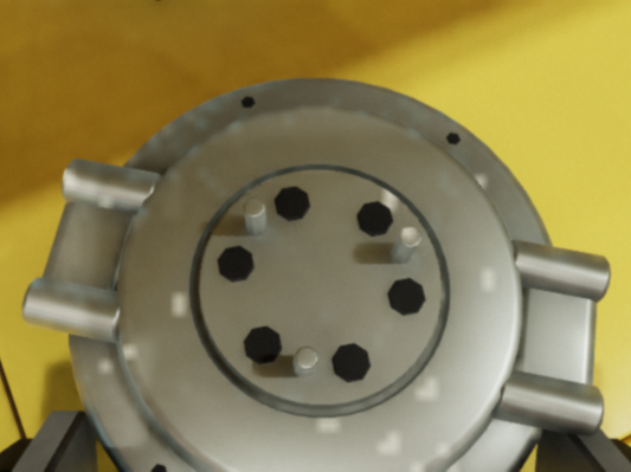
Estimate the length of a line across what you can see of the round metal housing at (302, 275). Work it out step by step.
Physical size ≈ 10.2 cm
Endpoints: (42, 275), (610, 275)
Size in pixels = 610 - 42 = 568 px
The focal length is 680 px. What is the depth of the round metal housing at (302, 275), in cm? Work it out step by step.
Depth = focal length × physical size / size in pixels = 680 × 10.2 / 568 = 12.2 cm
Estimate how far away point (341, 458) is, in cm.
11.1
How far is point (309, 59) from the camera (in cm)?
22.4
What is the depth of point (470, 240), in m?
0.12
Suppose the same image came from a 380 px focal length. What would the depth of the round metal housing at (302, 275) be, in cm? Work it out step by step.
Depth = focal length × physical size / size in pixels = 380 × 10.2 / 568 = 6.8 cm
